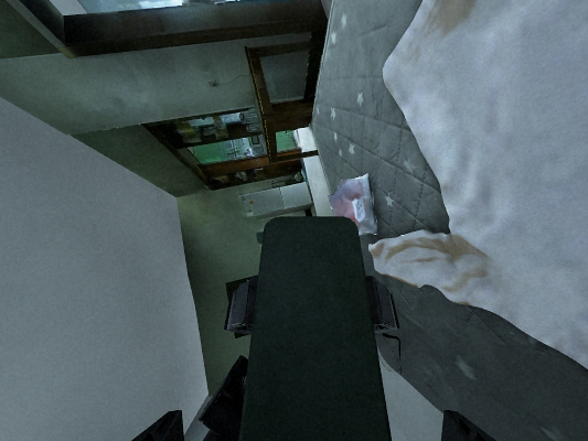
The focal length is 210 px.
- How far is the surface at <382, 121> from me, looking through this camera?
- 0.297 m
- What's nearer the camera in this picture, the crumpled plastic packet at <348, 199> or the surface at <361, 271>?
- The surface at <361, 271>
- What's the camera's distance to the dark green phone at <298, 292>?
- 0.124 m
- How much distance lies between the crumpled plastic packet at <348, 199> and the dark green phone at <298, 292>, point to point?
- 0.285 m
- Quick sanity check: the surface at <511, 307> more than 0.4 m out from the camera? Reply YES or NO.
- NO
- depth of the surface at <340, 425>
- 0.092 m
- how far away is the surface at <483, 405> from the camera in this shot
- 0.224 m
